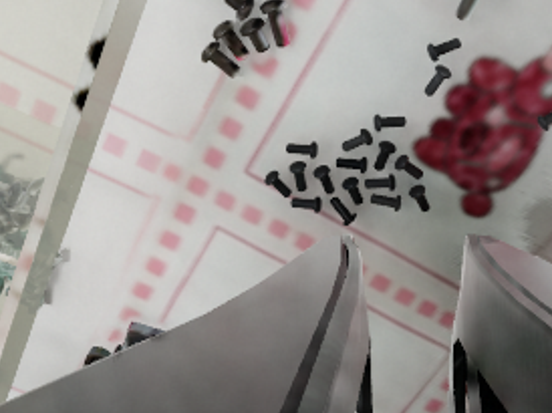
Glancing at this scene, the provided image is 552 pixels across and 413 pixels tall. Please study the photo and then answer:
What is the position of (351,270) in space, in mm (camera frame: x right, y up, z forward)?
(6, -5, 58)

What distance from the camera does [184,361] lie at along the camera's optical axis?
0.036 meters

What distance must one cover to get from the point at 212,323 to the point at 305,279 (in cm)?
1.4

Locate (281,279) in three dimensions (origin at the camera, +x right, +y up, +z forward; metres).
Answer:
(0.000, -0.006, 0.056)

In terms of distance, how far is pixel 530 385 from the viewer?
1.76 inches

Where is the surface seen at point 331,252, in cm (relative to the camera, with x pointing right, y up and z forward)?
(0.5, -0.4, 6.8)

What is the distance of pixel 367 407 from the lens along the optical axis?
2.75 inches

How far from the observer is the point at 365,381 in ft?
0.235

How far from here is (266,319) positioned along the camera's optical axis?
0.143 ft

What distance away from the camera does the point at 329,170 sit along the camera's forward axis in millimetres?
144

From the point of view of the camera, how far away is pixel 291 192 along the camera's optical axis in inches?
5.82

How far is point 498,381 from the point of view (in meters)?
0.054

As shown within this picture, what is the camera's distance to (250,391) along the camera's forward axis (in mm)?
31
